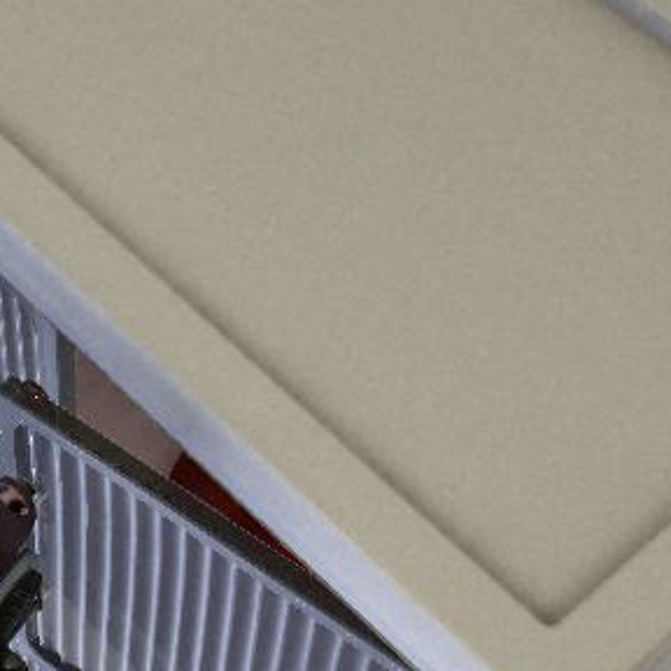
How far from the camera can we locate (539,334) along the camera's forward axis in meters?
0.63

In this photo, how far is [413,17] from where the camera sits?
72.3 cm

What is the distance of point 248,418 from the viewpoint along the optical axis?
582 millimetres

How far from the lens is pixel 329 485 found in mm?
569

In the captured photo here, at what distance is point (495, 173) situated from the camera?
0.68m

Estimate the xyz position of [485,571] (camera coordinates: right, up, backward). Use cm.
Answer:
(4.8, -7.6, -56.9)

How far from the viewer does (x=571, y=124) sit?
27.39 inches

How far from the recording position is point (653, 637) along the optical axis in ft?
1.80

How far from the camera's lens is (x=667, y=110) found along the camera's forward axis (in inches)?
27.78

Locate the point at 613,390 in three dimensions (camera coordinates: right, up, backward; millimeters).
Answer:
(96, -19, -620)

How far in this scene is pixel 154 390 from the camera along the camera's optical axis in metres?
0.60
